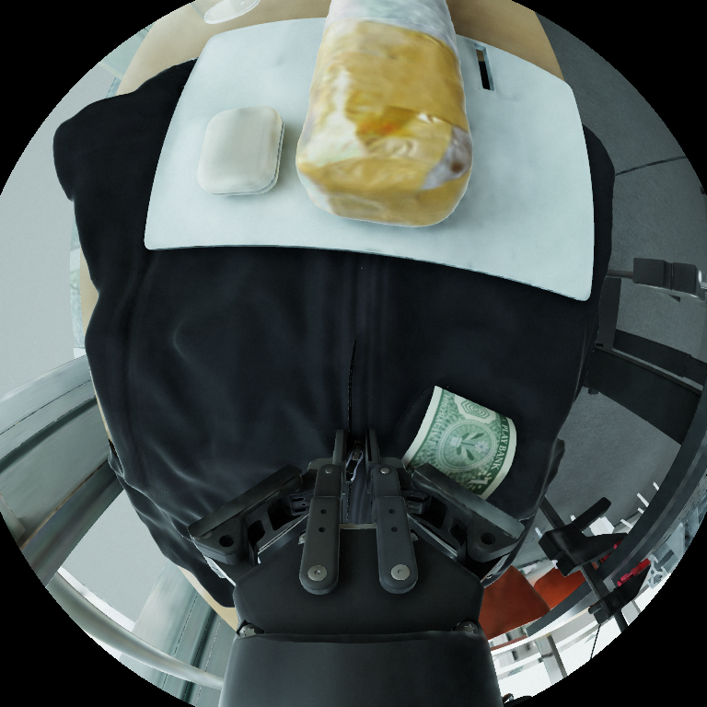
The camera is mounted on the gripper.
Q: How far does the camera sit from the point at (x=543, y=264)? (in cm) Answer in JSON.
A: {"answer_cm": 12.7}
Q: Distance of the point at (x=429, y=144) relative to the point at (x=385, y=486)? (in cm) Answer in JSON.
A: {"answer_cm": 13.0}
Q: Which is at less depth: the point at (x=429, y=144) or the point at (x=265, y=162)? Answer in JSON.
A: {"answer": "point at (x=429, y=144)"}
